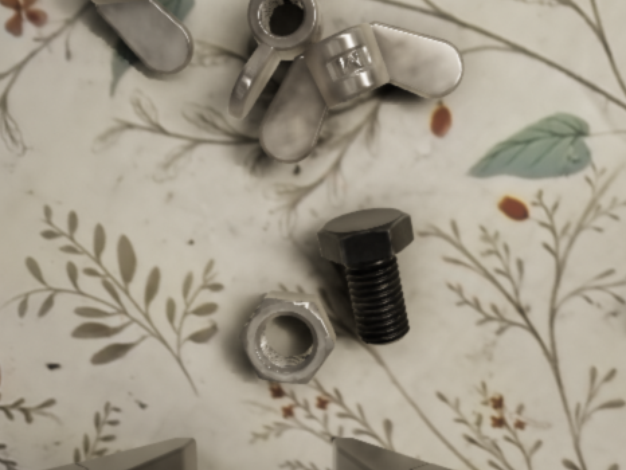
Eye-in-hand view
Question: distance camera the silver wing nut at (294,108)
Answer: 18.8 centimeters

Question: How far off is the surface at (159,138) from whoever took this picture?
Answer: 20.5 centimeters

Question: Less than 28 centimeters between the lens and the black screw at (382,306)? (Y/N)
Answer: Y

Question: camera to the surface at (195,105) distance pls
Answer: 20.3 centimeters

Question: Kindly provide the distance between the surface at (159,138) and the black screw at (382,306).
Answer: 7.8 centimeters

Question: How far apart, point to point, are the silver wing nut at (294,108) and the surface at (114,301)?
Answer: 7.8 centimeters

